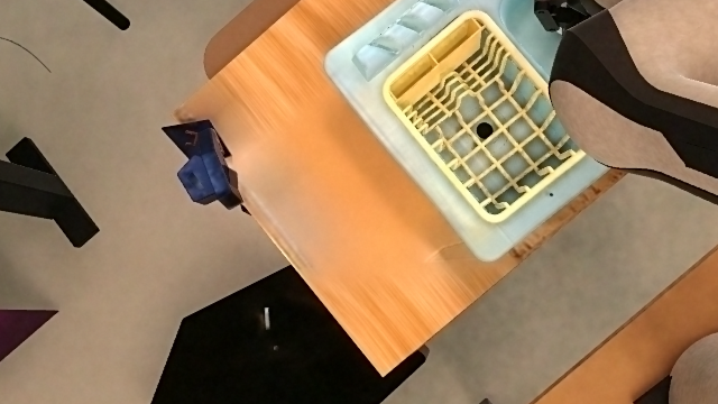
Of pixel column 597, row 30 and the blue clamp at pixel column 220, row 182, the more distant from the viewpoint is the blue clamp at pixel column 220, row 182.
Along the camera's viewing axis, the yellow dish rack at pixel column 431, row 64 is 843 millimeters out.
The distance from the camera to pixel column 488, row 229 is 796 millimeters.
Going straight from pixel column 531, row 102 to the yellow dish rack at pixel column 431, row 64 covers 108 millimeters.
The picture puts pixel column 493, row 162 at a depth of 850 millimeters.
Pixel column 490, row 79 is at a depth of 867 millimeters.
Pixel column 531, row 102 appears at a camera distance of 824 millimeters.
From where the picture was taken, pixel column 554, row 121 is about 832 millimeters away.
